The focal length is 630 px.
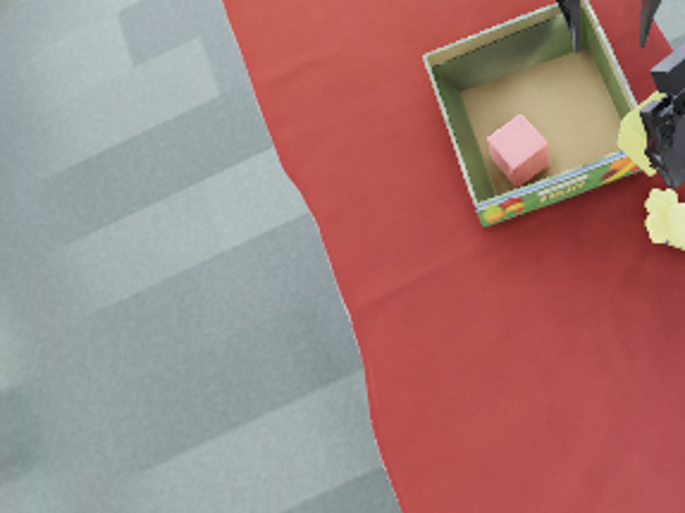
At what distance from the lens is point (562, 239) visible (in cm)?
83.4

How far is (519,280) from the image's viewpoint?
0.84 m

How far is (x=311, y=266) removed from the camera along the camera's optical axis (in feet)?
5.98

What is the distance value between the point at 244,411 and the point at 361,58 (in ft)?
3.45

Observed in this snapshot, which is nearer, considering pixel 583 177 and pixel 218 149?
pixel 583 177

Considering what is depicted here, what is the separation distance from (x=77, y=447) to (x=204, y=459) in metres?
0.37

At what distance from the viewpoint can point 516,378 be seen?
79.6 cm

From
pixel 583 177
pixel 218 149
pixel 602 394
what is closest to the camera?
pixel 602 394

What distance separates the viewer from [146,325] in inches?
76.35

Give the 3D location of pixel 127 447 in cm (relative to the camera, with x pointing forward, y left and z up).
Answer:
(183.3, 55.2, -51.5)

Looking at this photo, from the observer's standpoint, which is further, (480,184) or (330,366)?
(330,366)

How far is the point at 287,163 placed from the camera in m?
1.03

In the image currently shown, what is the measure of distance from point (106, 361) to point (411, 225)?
131.0 centimetres

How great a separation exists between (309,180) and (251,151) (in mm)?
1055

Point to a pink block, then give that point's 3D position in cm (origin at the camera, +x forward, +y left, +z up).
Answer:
(526,149), at (82.5, -24.7, 14.4)

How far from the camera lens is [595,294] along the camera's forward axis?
0.79 meters

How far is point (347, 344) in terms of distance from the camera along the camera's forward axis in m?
1.71

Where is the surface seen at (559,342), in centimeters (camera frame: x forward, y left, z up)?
(79.0, -28.6, -11.3)
